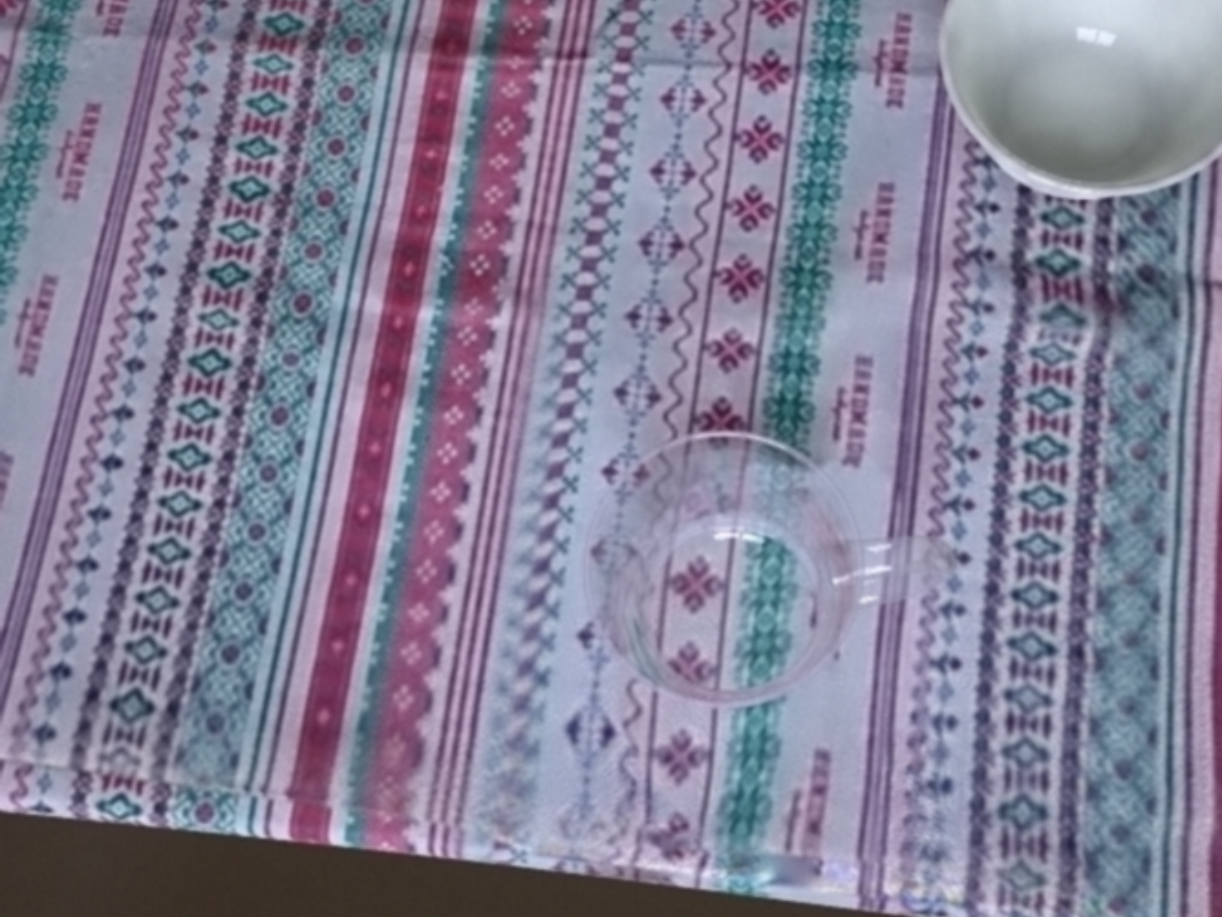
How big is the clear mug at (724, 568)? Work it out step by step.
Real size ~ 7.9 cm
Endpoints: (610, 651), (837, 486)
Size in pixels = sqrt((837 - 610)**2 + (651 - 486)**2) = 281 px
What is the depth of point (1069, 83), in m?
0.513
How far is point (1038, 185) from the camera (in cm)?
47.5
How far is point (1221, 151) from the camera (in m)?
0.452
